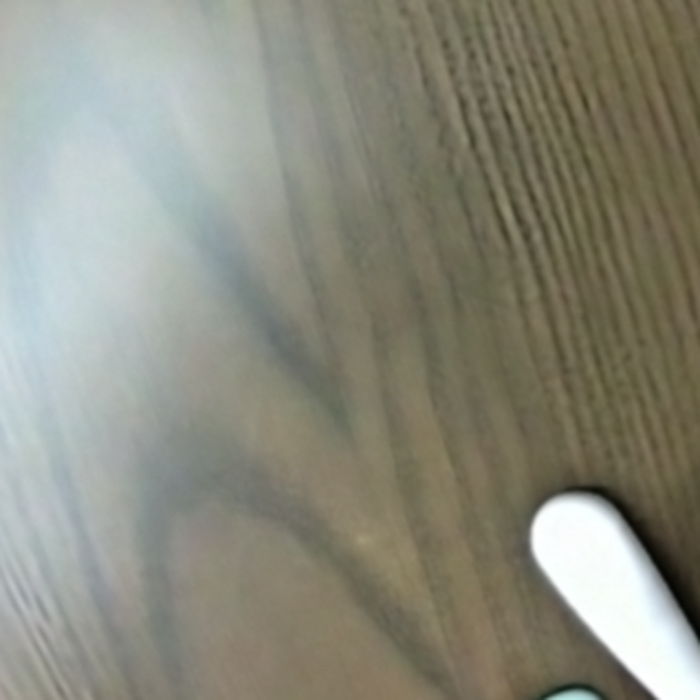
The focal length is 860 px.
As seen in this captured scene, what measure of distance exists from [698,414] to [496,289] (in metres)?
0.056

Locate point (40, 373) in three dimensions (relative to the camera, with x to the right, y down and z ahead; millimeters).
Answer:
(-77, 6, 204)

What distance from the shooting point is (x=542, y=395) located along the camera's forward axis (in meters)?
0.190

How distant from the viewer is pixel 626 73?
0.175 metres

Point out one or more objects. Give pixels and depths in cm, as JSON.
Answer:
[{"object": "fork", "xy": [687, 681], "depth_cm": 18.8}]

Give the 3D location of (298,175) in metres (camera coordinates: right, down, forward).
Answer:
(-0.012, -0.039, 0.188)

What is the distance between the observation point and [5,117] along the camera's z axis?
194 mm

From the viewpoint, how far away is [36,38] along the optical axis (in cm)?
19.0

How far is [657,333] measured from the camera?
0.184m

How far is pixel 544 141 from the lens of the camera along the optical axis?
18.0 cm

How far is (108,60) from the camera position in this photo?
0.189m

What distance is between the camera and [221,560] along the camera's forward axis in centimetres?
20.6
